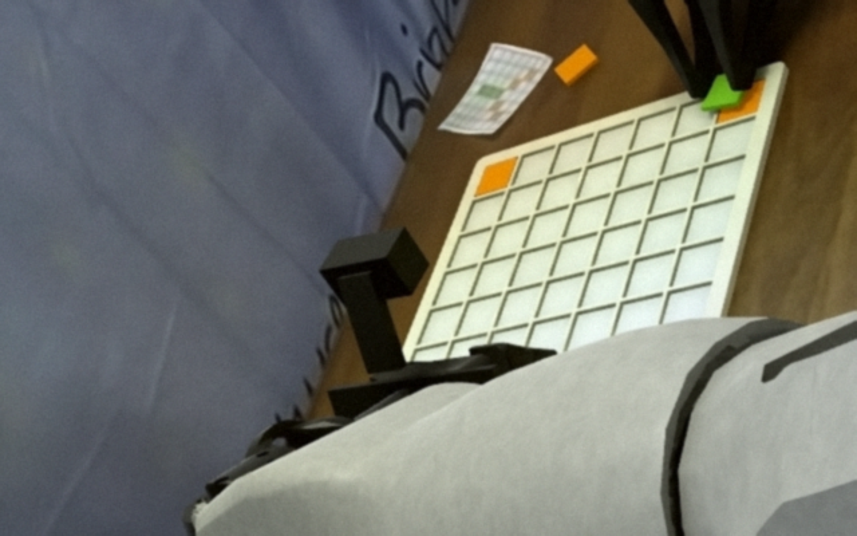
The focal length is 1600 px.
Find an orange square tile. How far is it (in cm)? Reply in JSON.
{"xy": [584, 58], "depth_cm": 104.1}
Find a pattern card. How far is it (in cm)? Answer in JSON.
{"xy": [513, 66], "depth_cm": 109.8}
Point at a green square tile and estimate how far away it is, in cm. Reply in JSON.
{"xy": [717, 98], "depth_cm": 89.9}
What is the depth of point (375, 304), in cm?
74.4
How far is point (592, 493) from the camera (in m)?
0.41
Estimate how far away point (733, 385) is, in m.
0.38
